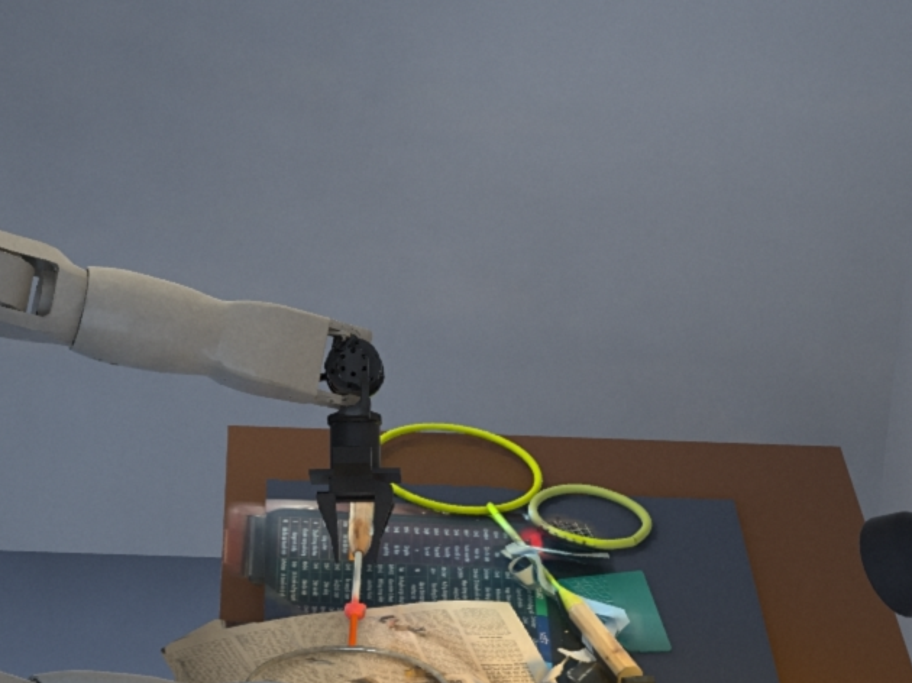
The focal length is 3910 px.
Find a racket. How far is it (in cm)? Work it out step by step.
Pixel: (534, 505)
Endpoints: (529, 501), (649, 531)
Span in pixels = √((649 - 529)² + (531 - 501)²) = 124 px
Actual span ≈ 15.1 cm
Depth = focal length × actual span / span in pixels = 3910 × 15.1 / 124 = 476.1 cm
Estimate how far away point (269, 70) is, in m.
6.173
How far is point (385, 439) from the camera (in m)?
4.748
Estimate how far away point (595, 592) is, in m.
4.414
